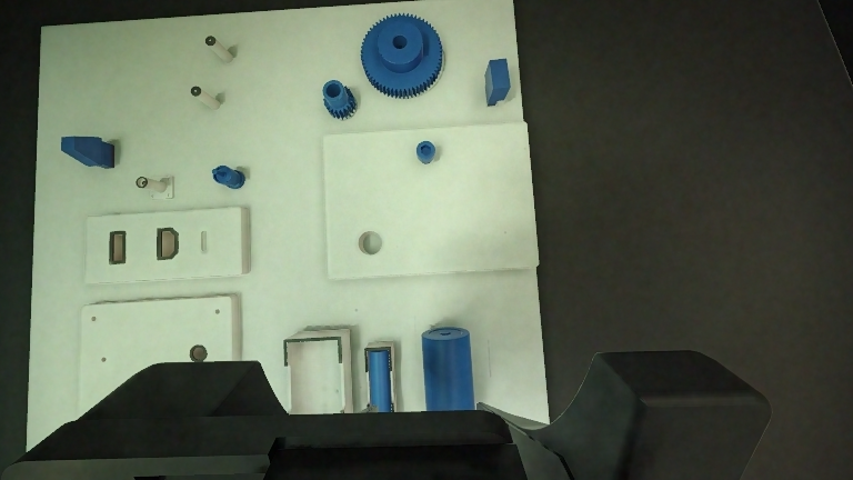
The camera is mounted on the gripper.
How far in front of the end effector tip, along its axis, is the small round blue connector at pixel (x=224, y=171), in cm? 10.4 cm
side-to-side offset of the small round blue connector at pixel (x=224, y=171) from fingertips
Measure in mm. 146 mm to the left
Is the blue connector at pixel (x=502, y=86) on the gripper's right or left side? right
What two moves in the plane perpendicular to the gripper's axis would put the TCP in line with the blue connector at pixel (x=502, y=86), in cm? 5.4 cm to the right, 16.7 cm up
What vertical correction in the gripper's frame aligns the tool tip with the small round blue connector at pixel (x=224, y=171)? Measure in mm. 110 mm up
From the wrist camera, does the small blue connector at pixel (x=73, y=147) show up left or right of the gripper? left
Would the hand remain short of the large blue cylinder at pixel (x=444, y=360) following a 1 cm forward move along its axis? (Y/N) Y
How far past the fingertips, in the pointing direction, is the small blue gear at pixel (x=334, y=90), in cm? 12.6 cm
